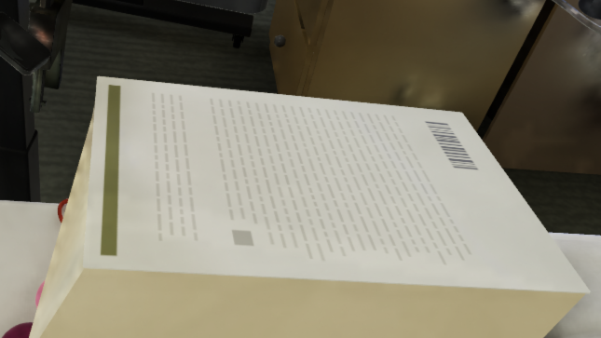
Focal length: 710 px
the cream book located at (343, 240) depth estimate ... 0.292 metres.
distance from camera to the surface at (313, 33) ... 1.435 metres.
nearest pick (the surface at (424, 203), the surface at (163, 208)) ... The surface at (163, 208).
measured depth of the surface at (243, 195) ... 0.300 metres.
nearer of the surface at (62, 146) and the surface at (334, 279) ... The surface at (334, 279).
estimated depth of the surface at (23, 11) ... 0.787 metres.
